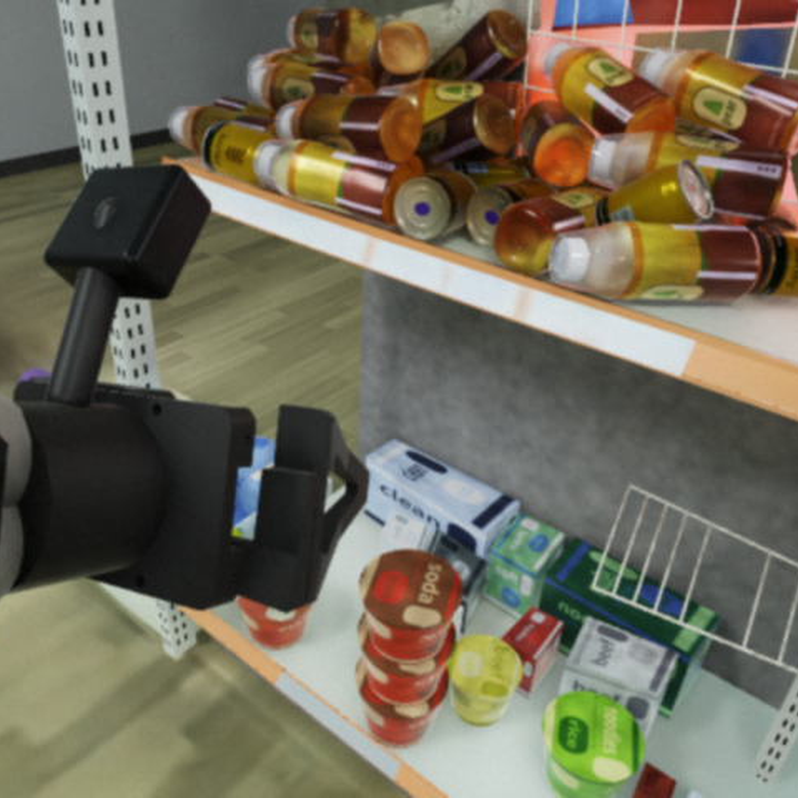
Measured across, the red noodle bowl seen at (426, 602) comes to 13.5 cm.
The 3D distance between the pear tea bottle seen at (763, 95) and the white box seen at (610, 657) comes to 80.1 cm.
Along the camera's viewing axis, the red noodle bowl seen at (426, 602) is 104.3 cm out.
